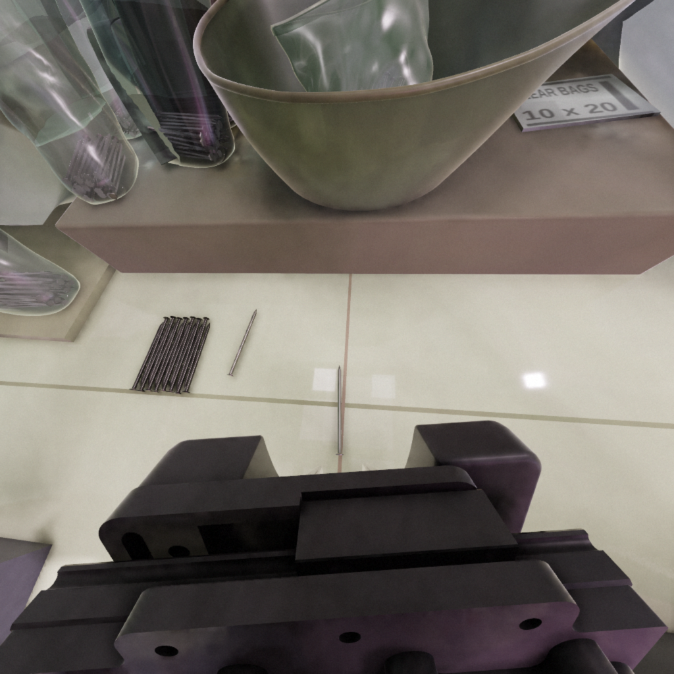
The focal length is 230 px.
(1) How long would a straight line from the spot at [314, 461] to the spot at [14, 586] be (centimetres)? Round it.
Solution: My estimate is 22 centimetres.
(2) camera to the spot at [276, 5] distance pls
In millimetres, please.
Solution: It's 206 millimetres away.
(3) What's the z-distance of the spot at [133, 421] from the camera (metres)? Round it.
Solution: The spot at [133, 421] sits about 0.21 metres away.
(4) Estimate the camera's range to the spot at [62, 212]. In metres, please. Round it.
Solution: The depth is 0.33 metres.
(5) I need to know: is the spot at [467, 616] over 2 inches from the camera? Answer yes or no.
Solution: No.
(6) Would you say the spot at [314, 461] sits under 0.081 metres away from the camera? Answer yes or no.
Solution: No.
